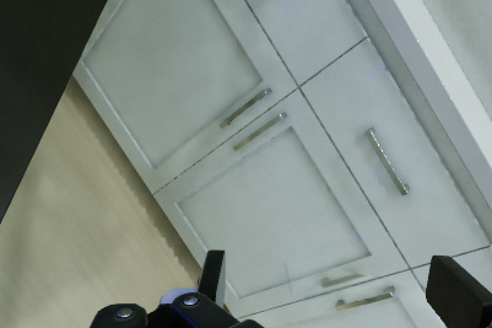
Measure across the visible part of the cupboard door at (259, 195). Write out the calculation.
Actual span ≈ 47.0 cm
Opposite edges: (226, 141), (320, 293)
Span in the image = √((320 − 226)² + (293 − 141)²) = 179 px
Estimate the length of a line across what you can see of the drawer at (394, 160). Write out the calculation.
Actual span ≈ 16.6 cm
Opposite edges: (358, 182), (429, 140)
Span in the image = √((429 − 358)² + (182 − 140)²) = 82 px
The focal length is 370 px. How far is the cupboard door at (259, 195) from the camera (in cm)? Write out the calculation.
Distance = focal length × actual span ÷ span in the image = 370 × 47.0 ÷ 179 = 97.2 cm
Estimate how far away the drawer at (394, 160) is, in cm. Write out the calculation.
Distance = focal length × actual span ÷ span in the image = 370 × 16.6 ÷ 82 = 74.9 cm
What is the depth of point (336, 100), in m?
0.76
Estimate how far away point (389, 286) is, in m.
0.86
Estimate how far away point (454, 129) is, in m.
0.67
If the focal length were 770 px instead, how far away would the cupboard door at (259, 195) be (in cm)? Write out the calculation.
Distance = focal length × actual span ÷ span in the image = 770 × 47.0 ÷ 179 = 202.2 cm
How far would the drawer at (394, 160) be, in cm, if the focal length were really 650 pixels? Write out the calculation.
Distance = focal length × actual span ÷ span in the image = 650 × 16.6 ÷ 82 = 131.6 cm
